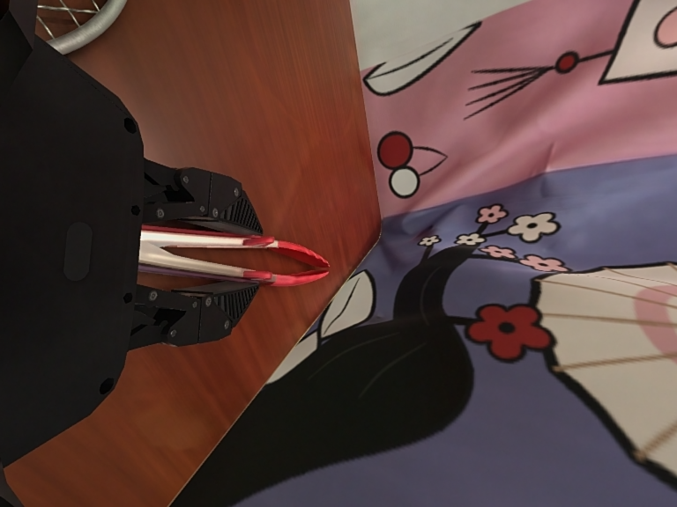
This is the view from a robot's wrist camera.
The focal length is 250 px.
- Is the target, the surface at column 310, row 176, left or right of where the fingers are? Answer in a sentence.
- To grasp the surface at column 310, row 176, the jaws have to slide right.
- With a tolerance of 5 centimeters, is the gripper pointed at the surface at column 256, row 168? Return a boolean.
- False
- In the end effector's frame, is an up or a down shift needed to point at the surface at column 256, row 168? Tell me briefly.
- Move the gripper up.
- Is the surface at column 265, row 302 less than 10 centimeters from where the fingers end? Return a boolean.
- True
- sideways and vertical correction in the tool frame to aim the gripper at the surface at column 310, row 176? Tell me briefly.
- Move the gripper 3.4 centimeters right and 10.5 centimeters up.
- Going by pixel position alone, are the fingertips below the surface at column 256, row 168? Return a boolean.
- True.
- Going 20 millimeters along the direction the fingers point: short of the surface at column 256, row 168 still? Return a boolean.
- True
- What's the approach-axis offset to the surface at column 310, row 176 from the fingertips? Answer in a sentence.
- Only counting the approach direction, the surface at column 310, row 176 is forward of the fingertip plane by 10.9 centimeters.
